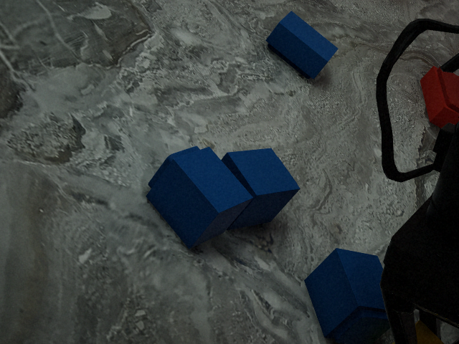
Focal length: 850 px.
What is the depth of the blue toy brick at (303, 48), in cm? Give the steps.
Physical span ≈ 4.8 cm
Edge pixels: (276, 26), (324, 65)
Apparent span = sqrt((324 - 276)^2 + (65 - 26)^2) = 62 px
Distance = focal length * physical span / apparent span = 850 * 4.8 / 62 = 65.8 cm
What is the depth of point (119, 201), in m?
0.455
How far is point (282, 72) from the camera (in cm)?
65.3
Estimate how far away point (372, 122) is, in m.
0.678
